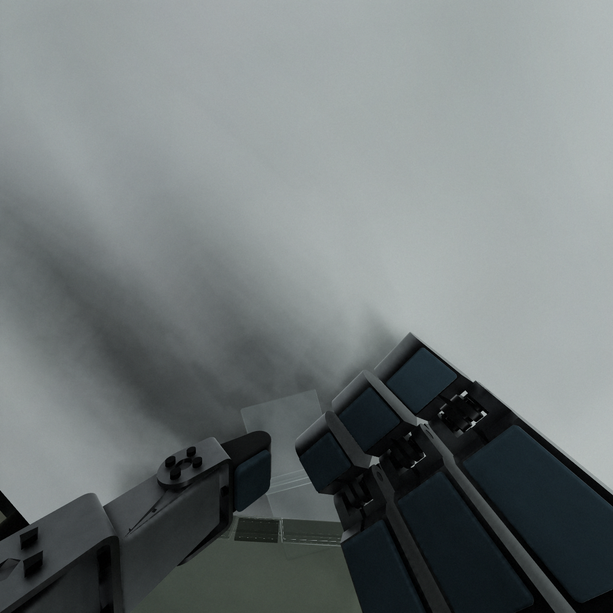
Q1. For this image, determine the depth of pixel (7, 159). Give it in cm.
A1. 10.5 centimetres

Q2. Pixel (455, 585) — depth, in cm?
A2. 6.4 centimetres

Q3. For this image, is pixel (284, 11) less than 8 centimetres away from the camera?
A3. no

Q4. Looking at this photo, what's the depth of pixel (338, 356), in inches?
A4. 5.1 inches

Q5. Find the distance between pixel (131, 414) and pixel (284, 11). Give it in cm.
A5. 22.8 centimetres

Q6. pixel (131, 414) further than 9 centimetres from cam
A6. yes

